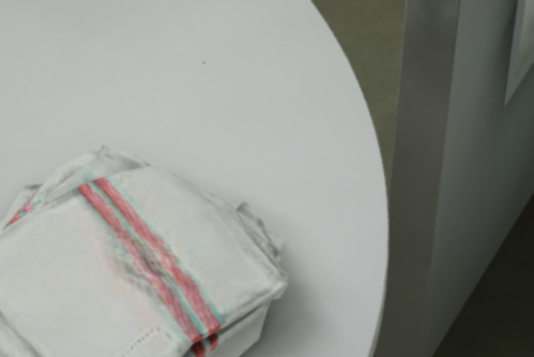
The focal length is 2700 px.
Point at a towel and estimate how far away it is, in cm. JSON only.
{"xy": [149, 249], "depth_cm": 192.6}
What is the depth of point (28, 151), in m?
2.09
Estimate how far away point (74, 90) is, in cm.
212.4
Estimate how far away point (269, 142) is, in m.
2.09
